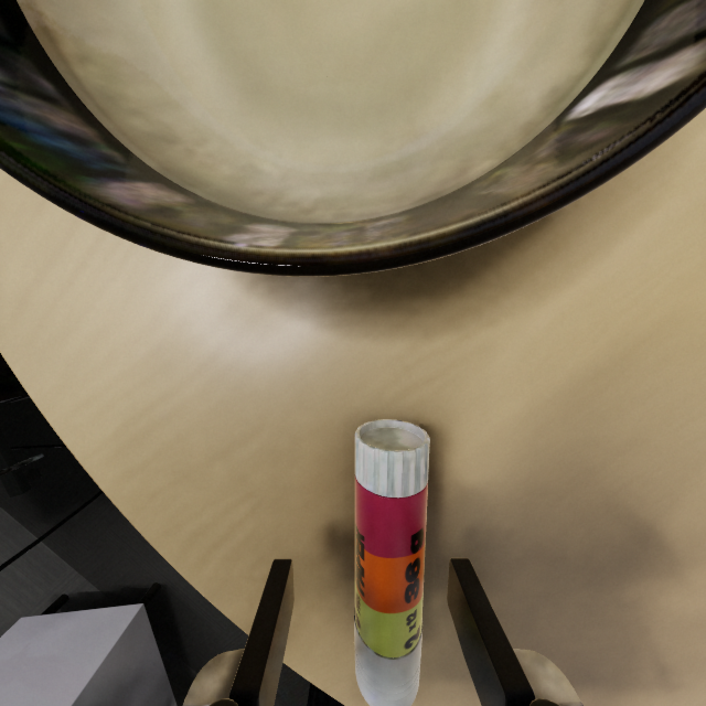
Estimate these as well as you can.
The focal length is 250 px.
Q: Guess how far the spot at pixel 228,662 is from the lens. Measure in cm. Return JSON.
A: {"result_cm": 7.0}
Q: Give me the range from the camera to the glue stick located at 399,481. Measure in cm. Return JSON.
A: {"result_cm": 8.6}
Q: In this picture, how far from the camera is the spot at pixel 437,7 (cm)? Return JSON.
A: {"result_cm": 8.0}
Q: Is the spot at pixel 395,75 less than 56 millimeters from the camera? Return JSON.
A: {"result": false}
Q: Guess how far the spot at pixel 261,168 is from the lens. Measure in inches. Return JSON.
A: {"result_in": 3.3}
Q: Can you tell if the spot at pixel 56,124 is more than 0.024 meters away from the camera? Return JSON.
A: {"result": true}
